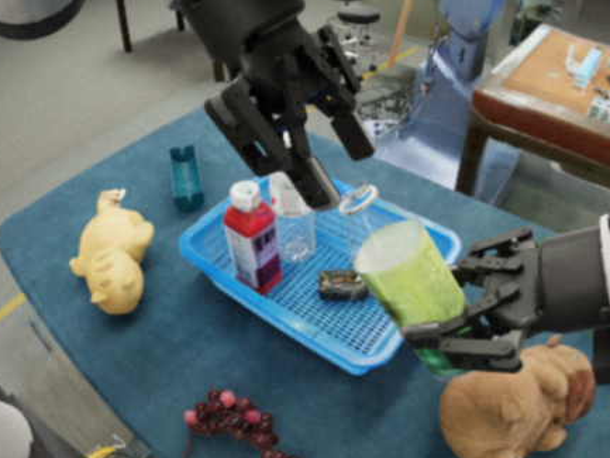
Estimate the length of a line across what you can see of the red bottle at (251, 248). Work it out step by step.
Actual size ~ 7.1 cm
Opposite edges: (229, 251), (278, 245)
Size in the image = sqrt((278 - 229)**2 + (251 - 245)**2) = 49 px
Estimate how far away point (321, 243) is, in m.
0.755
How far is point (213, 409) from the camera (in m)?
0.442
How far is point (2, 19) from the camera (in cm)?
23.0
